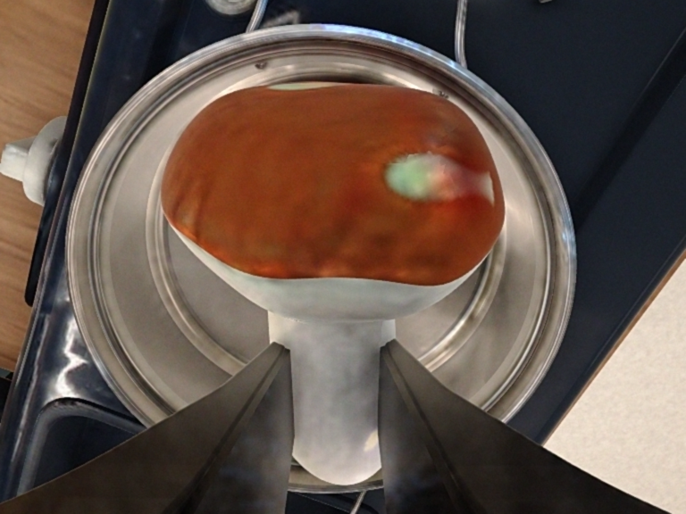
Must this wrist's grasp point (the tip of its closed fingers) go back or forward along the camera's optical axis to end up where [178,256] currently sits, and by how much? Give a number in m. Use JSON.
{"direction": "forward", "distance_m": 0.021}

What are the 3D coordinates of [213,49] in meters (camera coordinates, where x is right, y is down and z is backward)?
(-0.021, -0.034, -0.086)

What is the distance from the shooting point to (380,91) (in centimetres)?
7.6

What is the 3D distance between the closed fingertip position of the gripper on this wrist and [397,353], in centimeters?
2.6

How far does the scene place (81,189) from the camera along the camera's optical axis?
9.5 cm

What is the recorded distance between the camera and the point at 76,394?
15.5cm

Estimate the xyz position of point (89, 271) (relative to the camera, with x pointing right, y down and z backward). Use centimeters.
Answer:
(-5.1, 0.3, -10.6)

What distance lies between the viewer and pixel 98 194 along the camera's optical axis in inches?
3.95

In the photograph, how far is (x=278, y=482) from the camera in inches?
3.32

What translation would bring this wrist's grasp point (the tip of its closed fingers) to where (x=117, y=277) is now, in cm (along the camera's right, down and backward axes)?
(-4.7, -1.5, -0.2)

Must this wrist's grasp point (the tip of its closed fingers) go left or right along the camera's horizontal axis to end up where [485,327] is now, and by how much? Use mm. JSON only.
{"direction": "right", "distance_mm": 37}

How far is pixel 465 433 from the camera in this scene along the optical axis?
2.16 inches

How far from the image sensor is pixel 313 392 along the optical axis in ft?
0.312

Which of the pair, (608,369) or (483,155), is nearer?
(483,155)

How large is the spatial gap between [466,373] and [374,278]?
7.5cm

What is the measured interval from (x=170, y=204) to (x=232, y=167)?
12 mm

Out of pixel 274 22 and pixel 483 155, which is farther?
pixel 274 22

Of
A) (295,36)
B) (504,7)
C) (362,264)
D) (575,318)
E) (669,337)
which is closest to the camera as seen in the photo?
(362,264)

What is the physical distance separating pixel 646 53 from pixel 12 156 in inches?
6.34

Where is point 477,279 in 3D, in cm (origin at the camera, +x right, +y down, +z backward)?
(3.4, 0.6, -13.3)

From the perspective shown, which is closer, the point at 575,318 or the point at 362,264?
the point at 362,264

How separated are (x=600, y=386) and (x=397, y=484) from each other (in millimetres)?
1070

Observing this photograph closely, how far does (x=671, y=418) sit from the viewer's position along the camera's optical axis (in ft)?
3.381

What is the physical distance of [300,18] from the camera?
121mm

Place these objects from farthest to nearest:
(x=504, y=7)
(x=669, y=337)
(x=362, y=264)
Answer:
(x=669, y=337) → (x=504, y=7) → (x=362, y=264)

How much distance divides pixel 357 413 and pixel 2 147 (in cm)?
15.3

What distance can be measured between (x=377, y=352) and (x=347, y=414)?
0.045 ft
